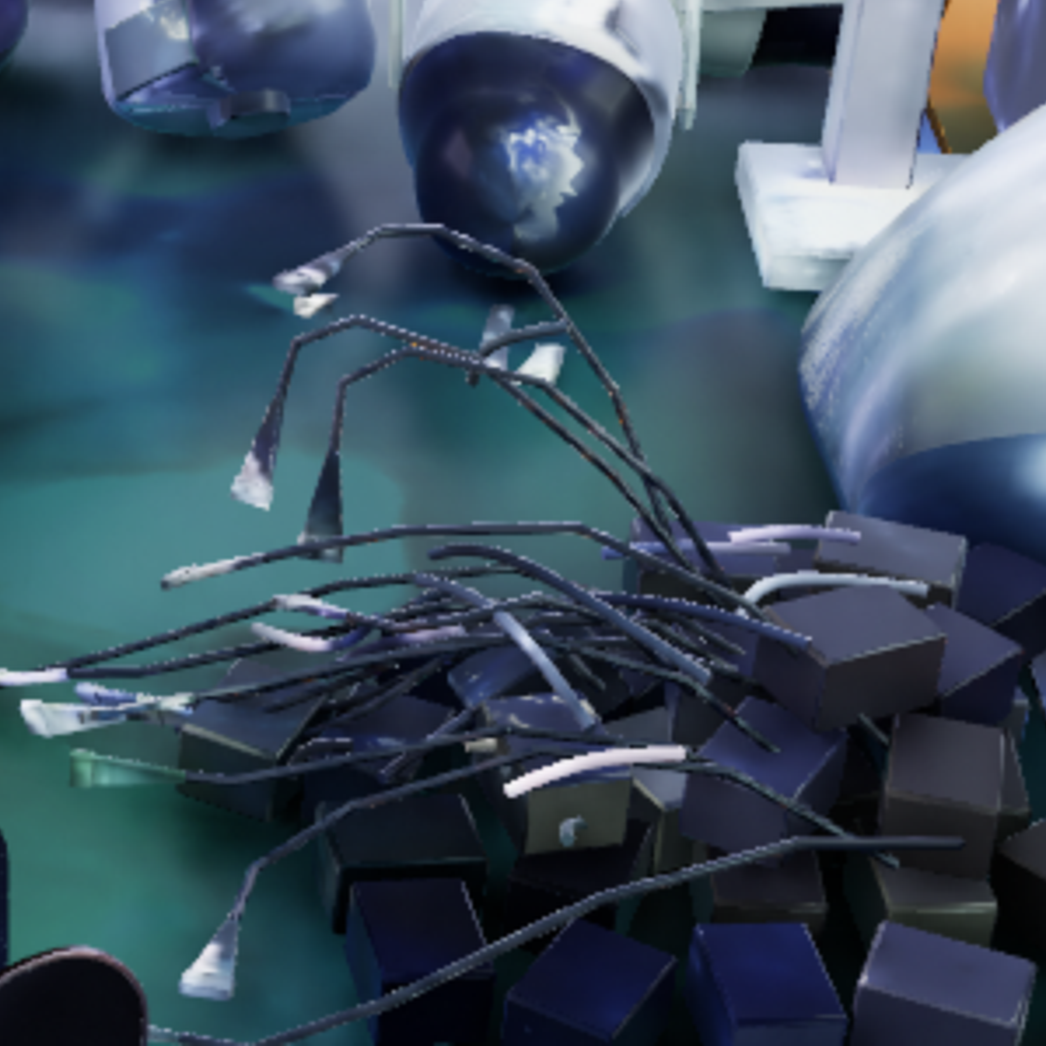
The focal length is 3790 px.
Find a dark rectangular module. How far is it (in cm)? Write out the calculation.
Pixel: (848, 648)
Opposite edges: (755, 678), (947, 633)
Size in pixels = sqrt((947 - 755)^2 + (678 - 633)^2) = 197 px
Physical size ≈ 6.6 cm
Distance = focal length * physical size / size in pixels = 3790 * 6.6 / 197 = 127.0 cm
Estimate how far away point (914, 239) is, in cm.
155.0
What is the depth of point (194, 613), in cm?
142.4
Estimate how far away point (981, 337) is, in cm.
145.2
